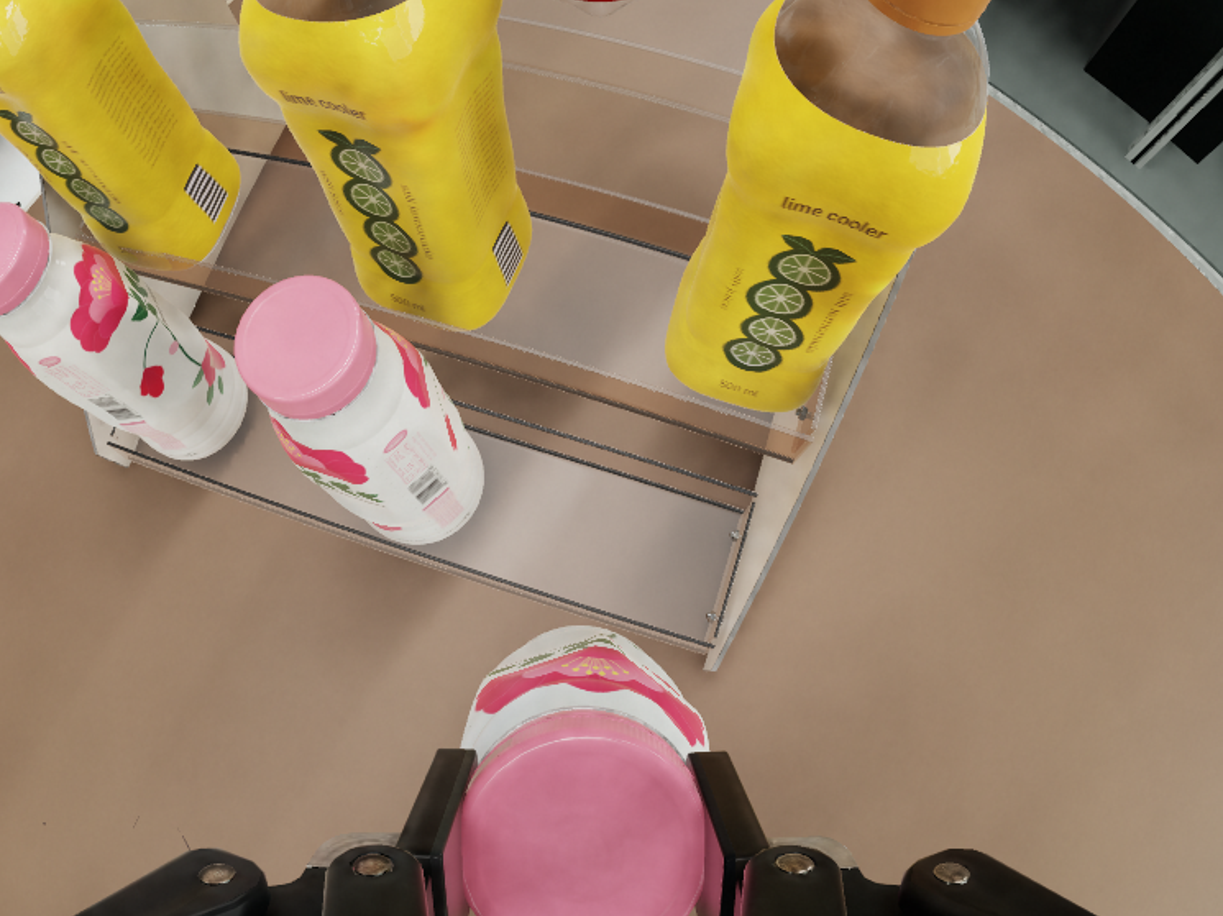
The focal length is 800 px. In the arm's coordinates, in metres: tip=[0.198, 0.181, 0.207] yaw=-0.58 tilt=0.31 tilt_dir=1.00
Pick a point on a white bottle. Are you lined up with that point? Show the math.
White bottle: pixel (115, 361)
Going straight down, the gripper lands at: (579, 722)
Gap right in the image ≈ -0.191 m
Gap up in the image ≈ 0.139 m
Image right, in the arm's axes = (cos(yaw), sin(yaw)) = (cos(-0.58), sin(-0.58)) = (0.836, -0.548)
Image up, in the arm's axes = (-sin(yaw), cos(yaw)) = (0.548, 0.836)
Move = gap right · image right + gap up · image up = -0.191 · (0.836, -0.548) + 0.139 · (0.548, 0.836) = (-0.084, 0.221) m
Goal = tip + move = (0.198, 0.181) + (-0.084, 0.221) = (0.114, 0.402) m
Distance to move = √((-0.084)² + 0.221²) = 0.236 m
Lined up (within 0.02 m)? 0.236 ≥ 0.02, so no
